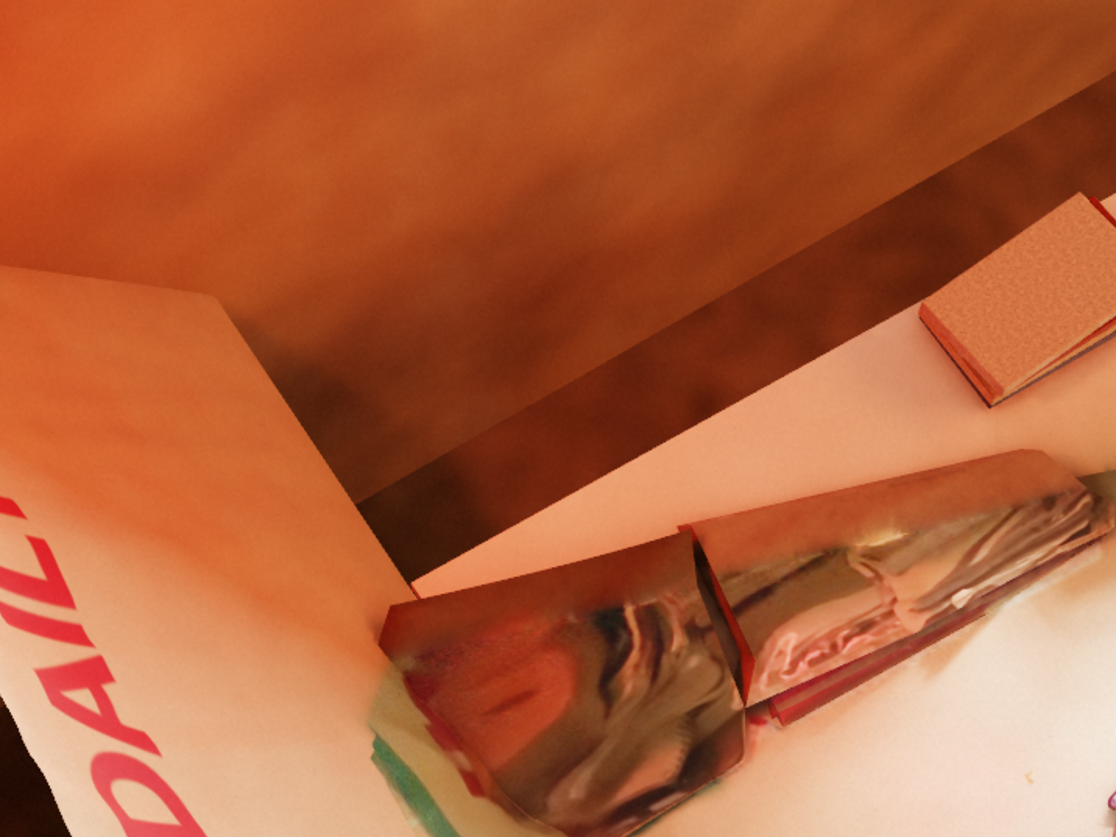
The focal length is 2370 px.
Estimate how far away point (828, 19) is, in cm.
277.7
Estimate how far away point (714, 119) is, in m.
2.833
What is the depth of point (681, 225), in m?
3.038
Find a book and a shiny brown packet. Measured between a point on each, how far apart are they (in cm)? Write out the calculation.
Book: at (1071, 276), depth: about 239.4 cm
Shiny brown packet: at (628, 660), depth: about 227.3 cm
Gap across the image: about 59.2 cm
Depth gap = 239.4 - 227.3 = 12.1 cm
Total distance = sqrt(gap across the image^2 + depth gap^2) = sqrt(59.2^2 + 12.1^2) = 60.4 cm
